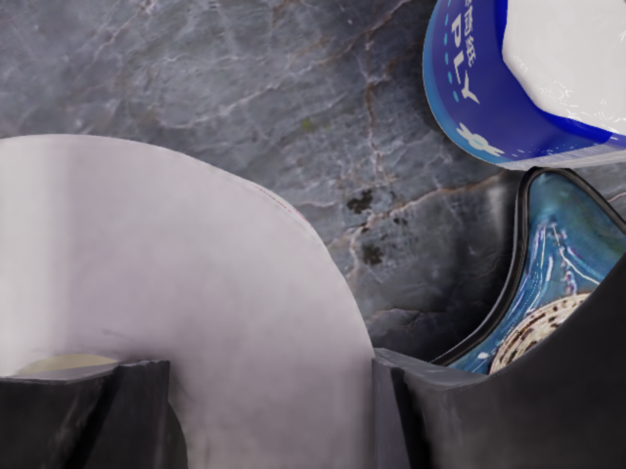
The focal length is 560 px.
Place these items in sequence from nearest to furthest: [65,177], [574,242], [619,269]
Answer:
[619,269] → [65,177] → [574,242]

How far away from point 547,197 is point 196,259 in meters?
0.198

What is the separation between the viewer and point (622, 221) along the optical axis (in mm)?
235

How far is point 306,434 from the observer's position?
93mm

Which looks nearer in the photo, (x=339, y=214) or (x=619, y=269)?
(x=619, y=269)

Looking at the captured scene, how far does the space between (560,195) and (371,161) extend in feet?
0.286

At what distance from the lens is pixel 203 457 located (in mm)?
93

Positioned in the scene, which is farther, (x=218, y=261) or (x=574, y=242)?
(x=574, y=242)

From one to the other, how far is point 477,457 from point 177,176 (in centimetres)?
6.3

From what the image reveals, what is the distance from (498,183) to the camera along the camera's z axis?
0.273m

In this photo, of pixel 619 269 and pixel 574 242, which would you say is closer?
pixel 619 269

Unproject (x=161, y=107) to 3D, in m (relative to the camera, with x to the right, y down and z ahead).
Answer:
(-0.073, -0.062, 0.270)

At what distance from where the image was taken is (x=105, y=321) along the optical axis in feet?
0.300

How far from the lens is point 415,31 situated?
26.8 cm

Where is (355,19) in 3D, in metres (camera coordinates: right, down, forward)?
(0.020, -0.104, 0.268)

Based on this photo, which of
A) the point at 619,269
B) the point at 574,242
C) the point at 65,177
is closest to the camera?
the point at 619,269

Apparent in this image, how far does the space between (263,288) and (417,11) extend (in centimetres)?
21.9

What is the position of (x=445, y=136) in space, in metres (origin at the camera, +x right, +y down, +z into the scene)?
(0.065, -0.048, 0.271)

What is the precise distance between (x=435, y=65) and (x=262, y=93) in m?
0.084

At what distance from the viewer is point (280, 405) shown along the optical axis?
93 millimetres

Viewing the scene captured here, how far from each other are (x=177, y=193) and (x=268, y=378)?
0.034 metres

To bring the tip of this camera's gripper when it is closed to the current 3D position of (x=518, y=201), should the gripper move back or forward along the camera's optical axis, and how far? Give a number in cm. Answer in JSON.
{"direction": "forward", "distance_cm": 11.7}

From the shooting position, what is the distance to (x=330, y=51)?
26.9cm

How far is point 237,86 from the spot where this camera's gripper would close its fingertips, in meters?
0.181

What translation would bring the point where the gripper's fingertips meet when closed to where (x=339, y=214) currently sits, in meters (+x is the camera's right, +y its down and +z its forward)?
(0.021, -0.032, 0.156)

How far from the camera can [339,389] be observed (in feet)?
0.304

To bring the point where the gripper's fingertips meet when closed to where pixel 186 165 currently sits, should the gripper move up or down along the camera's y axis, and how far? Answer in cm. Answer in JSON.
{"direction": "up", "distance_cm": 3.4}
